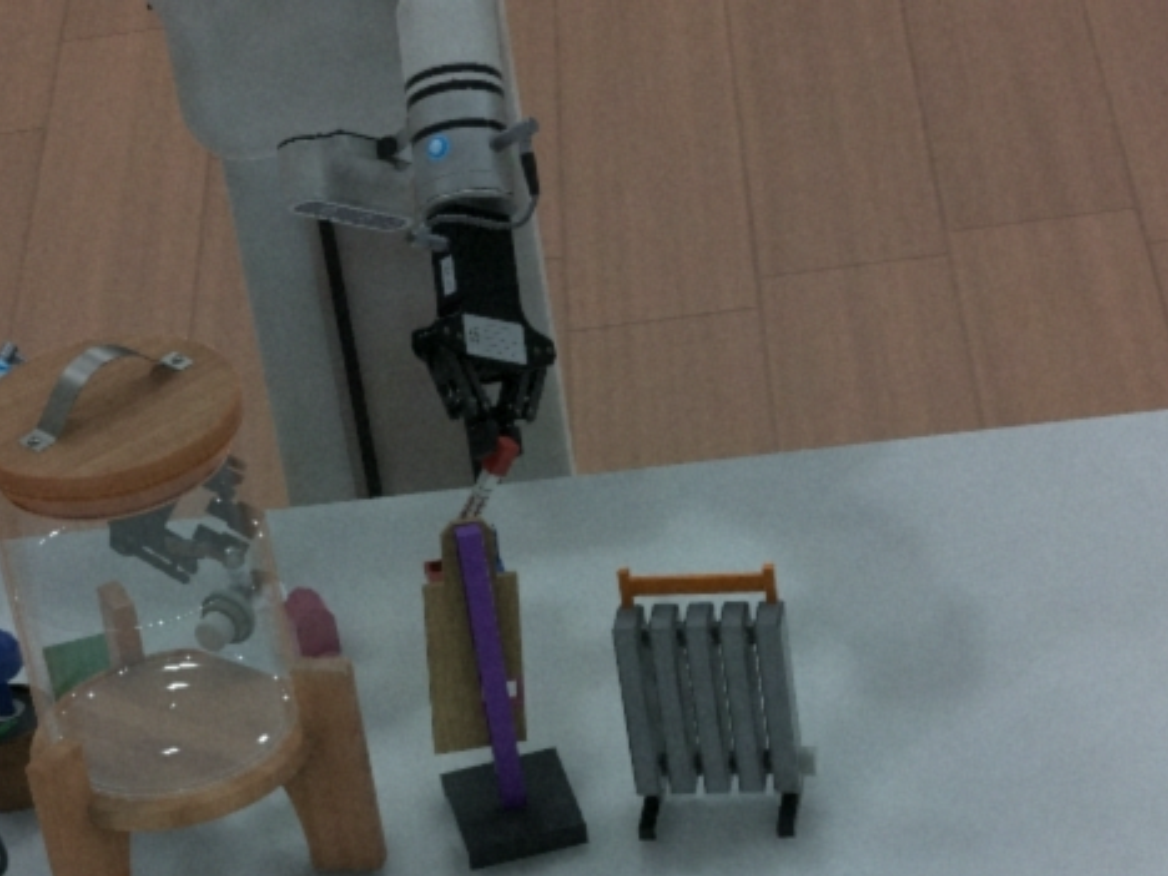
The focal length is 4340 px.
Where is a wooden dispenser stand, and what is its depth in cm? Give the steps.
Position in the image: (333, 782)
Edge pixels: (47, 854), (371, 768)
Span in the image = sqrt((371 - 47)**2 + (854 - 768)**2) = 335 px
True span ~ 19.1 cm
Depth = focal length * true span / span in the image = 4340 * 19.1 / 335 = 247.4 cm
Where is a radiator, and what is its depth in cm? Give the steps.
Position in the image: (662, 695)
Edge pixels: (624, 714), (795, 691)
Span in the image = sqrt((795 - 624)**2 + (714 - 691)**2) = 173 px
True span ~ 9.9 cm
Depth = focal length * true span / span in the image = 4340 * 9.9 / 173 = 248.4 cm
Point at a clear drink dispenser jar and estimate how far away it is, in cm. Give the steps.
Position in the image: (103, 587)
Edge pixels: (20, 650), (284, 588)
Span in the image = sqrt((284 - 20)**2 + (650 - 588)**2) = 271 px
True span ~ 15.0 cm
Depth = focal length * true span / span in the image = 4340 * 15.0 / 271 = 240.2 cm
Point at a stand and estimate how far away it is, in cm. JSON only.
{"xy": [522, 822], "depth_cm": 249.7}
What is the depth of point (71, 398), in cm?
232.4
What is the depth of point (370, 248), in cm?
297.9
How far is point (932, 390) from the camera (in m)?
4.278
